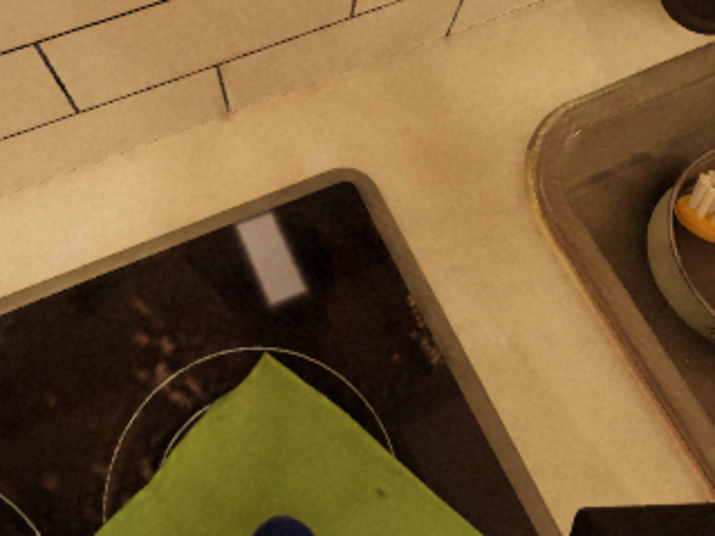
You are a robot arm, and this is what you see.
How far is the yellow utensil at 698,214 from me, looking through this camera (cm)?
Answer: About 29.4 centimeters.
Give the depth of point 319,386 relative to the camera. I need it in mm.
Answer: About 203 millimeters.
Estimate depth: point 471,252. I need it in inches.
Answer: About 9.0 inches.
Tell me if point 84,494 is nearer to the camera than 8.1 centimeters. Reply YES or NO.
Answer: NO.
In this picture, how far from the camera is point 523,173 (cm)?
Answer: About 24.0 centimeters.
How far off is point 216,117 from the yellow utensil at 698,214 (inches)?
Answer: About 8.7 inches.
